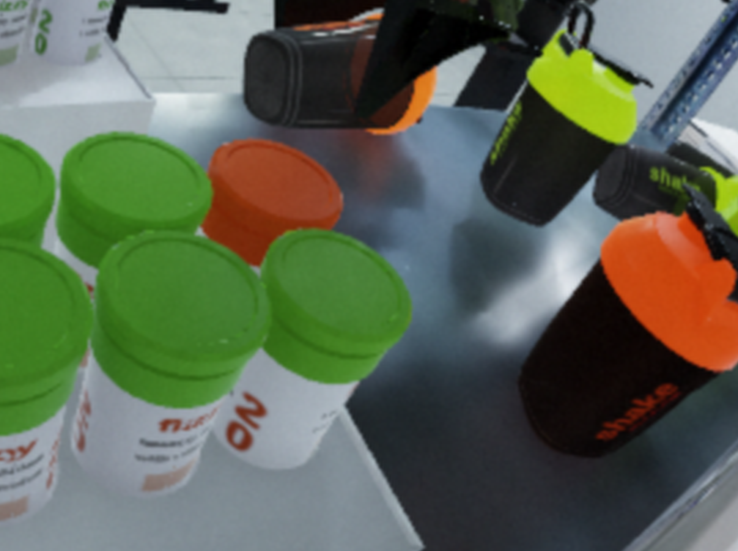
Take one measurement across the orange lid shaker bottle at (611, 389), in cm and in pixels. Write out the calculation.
Real size: about 7.3 cm
Endpoints: (546, 326), (649, 427)
Size in the image = sqrt((649 - 546)^2 + (427 - 326)^2) = 144 px
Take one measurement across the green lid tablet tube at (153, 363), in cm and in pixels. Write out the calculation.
Real size: about 2.7 cm
Endpoints: (91, 354), (241, 376)
Size in the image = sqrt((241 - 91)^2 + (376 - 354)^2) = 152 px
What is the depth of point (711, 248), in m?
0.278
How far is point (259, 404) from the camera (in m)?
0.150
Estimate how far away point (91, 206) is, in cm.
12.4
